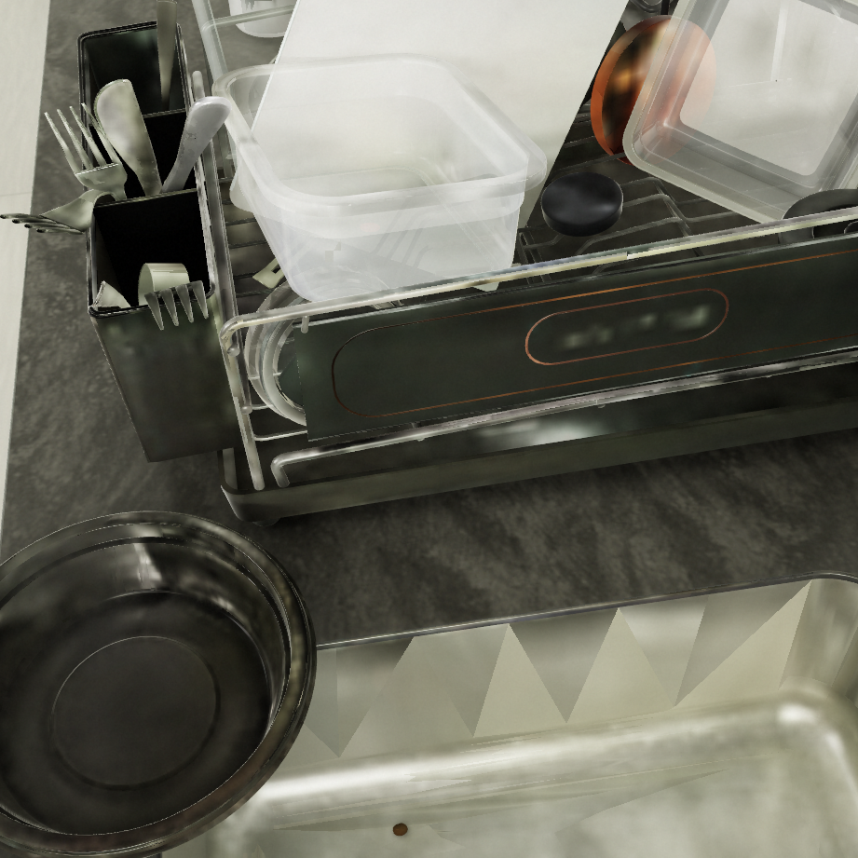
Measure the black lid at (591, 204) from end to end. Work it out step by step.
Real span ≈ 4.7 cm
Opposite edges: (541, 204), (622, 204)
Span in pixels = 622 − 541 = 81 px
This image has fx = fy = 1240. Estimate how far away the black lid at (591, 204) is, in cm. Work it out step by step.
Depth = focal length × real span / span in pixels = 1240 × 4.7 / 81 = 72.0 cm
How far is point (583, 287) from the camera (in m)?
0.594
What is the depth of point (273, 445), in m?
0.706
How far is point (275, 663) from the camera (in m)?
0.613
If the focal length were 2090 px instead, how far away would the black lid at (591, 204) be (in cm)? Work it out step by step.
Depth = focal length × real span / span in pixels = 2090 × 4.7 / 81 = 121.3 cm
